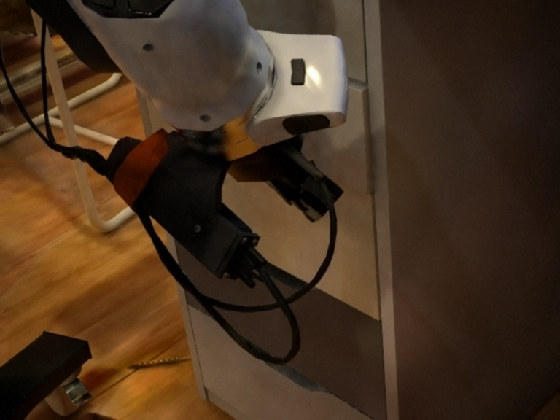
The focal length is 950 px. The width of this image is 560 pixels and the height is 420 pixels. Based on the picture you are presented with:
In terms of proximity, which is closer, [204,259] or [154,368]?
[204,259]

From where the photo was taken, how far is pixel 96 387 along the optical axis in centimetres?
134.9

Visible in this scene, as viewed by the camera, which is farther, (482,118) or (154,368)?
(154,368)

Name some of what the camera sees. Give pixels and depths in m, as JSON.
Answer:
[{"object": "furniture", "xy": [49, 56], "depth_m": 1.456}]

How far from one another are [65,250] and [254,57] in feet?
3.563

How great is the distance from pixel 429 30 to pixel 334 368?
398 millimetres

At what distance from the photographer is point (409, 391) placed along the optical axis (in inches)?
37.80

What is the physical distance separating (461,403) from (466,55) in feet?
1.375

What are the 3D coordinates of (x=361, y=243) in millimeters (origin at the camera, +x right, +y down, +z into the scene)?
(75, 31, 873)

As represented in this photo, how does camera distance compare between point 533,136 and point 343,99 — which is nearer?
point 343,99

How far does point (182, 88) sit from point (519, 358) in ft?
2.250

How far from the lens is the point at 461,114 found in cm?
85.3

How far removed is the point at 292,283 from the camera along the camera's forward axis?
3.290 ft

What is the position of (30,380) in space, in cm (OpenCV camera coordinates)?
(-30.4, 20.8, 116.1)

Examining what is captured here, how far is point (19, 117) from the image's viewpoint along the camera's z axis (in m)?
2.061

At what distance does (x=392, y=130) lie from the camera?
2.578 feet

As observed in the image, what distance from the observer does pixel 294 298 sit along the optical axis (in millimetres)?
691

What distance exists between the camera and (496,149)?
3.015ft
